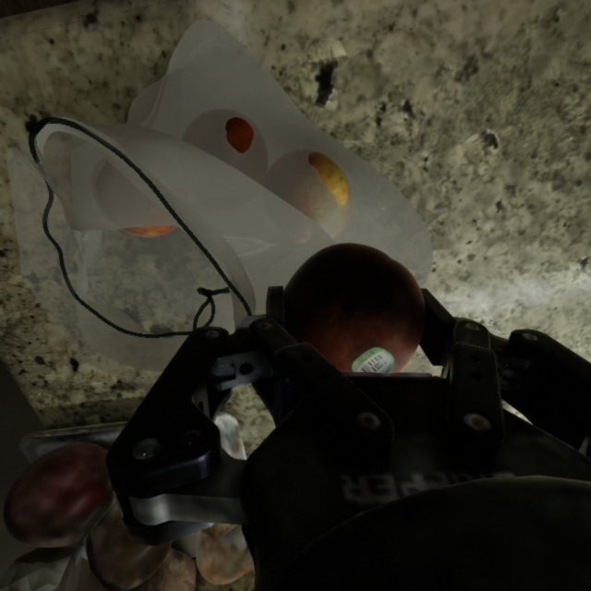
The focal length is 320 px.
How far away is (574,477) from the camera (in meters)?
0.070

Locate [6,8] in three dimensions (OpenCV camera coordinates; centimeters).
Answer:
(-82.8, -82.3, 92.9)

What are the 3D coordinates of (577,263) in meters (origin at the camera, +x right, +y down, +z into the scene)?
(0.280, -0.032, 0.321)

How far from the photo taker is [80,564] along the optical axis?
334 millimetres

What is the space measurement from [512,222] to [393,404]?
29.3cm

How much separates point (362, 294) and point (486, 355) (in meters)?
0.047

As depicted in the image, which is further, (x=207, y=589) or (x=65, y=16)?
(x=207, y=589)

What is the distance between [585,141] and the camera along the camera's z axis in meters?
0.275

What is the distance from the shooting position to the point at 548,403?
11.5cm

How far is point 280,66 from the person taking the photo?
0.812ft

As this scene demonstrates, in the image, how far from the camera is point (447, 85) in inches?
10.06

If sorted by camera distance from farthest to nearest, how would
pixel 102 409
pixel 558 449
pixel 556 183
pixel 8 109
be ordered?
pixel 102 409 → pixel 556 183 → pixel 8 109 → pixel 558 449

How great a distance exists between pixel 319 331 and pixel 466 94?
0.251 m

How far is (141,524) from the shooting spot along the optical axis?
0.074m

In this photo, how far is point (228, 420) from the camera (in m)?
0.365

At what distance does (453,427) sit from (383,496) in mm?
23

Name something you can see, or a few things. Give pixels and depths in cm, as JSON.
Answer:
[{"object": "yellow-orange fruit", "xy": [339, 187], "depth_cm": 23.1}, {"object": "orange-red fruit", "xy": [235, 136], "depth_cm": 21.3}, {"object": "red onion", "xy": [62, 477], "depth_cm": 32.3}]

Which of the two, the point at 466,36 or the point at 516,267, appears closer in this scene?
the point at 466,36
